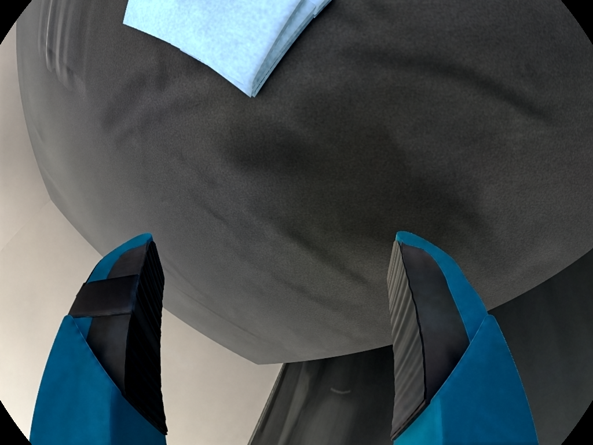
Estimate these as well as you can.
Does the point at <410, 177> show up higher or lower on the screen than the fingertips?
The point at <410, 177> is higher in the picture.
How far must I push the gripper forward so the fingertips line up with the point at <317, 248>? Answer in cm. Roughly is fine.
11 centimeters in the pointing direction.
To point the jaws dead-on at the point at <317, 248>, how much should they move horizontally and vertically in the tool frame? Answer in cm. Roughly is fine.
It's 3 centimeters right and 6 centimeters down in the gripper's frame.
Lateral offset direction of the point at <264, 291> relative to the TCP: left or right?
Looks like left.
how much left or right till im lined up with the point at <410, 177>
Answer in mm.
Close to 91 millimeters right.
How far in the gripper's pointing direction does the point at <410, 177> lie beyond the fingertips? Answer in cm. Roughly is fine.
Roughly 6 centimeters.
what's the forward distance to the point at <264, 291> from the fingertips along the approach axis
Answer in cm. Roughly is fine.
16 centimeters along the approach axis.
